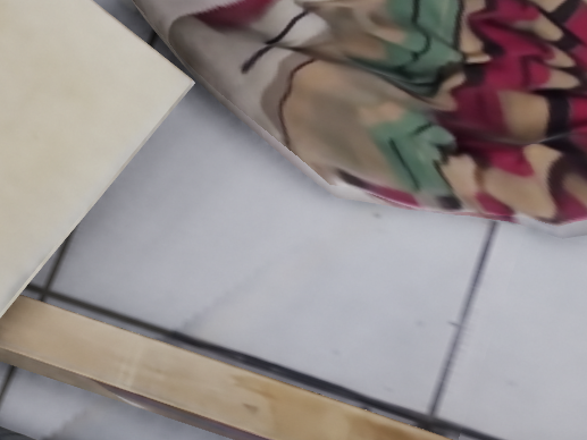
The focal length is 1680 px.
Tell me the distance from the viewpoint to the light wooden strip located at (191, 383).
764 mm.
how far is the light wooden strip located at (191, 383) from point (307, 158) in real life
126 mm.
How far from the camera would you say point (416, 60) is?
848 mm.
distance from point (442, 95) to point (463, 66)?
19 mm.
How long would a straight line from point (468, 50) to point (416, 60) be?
27 mm.
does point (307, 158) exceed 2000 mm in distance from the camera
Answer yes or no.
No.
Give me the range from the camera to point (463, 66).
841 mm.
